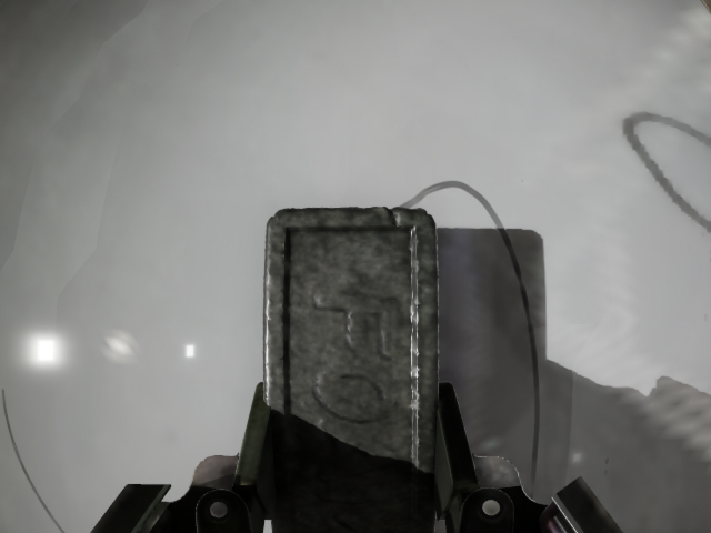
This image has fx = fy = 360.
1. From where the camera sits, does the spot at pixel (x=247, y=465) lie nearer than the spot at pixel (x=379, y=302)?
yes
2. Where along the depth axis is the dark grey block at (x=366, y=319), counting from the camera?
10.0 centimetres
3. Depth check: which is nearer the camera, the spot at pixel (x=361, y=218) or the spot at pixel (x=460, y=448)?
the spot at pixel (x=460, y=448)
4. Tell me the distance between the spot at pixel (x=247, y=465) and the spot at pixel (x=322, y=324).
4.3 centimetres
